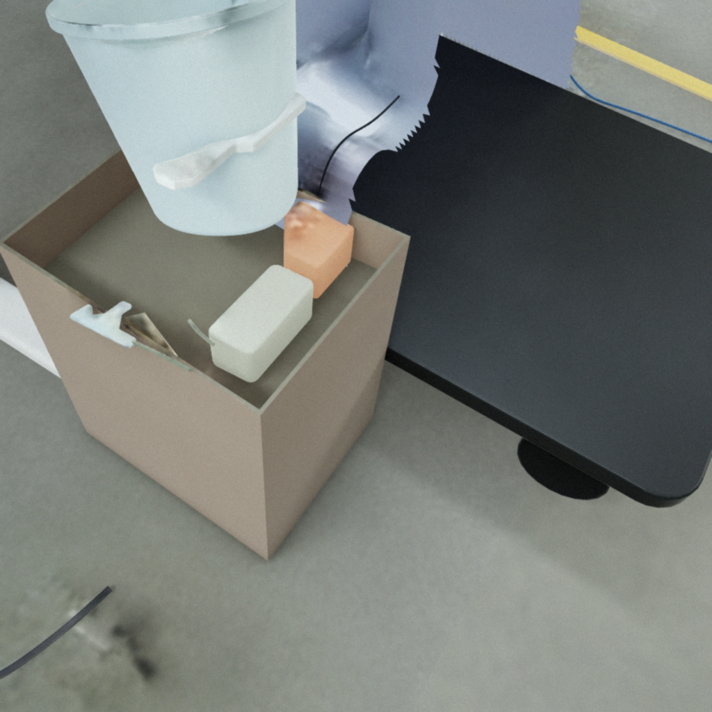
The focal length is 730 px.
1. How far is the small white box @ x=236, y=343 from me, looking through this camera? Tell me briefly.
The small white box @ x=236, y=343 sits about 62.0 cm away.
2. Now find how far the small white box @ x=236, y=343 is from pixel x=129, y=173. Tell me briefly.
25.6 cm or so.
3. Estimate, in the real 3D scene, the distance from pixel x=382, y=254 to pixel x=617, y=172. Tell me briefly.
Estimated: 49.8 cm.
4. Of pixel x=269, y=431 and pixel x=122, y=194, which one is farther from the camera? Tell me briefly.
Pixel x=122, y=194 is the farther one.
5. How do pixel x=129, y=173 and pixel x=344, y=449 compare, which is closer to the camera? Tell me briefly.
That's pixel x=129, y=173.
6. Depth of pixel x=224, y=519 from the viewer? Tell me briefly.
About 85.1 cm.
